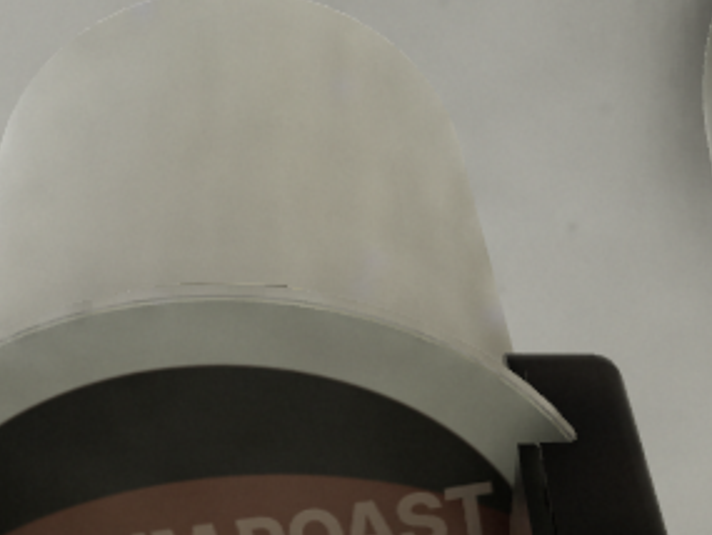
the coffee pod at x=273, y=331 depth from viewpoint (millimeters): 105
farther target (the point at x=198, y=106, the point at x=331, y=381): point at x=198, y=106
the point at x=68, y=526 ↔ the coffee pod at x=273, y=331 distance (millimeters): 19
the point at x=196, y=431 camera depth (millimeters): 109
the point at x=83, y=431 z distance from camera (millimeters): 108
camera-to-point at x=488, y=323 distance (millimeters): 123
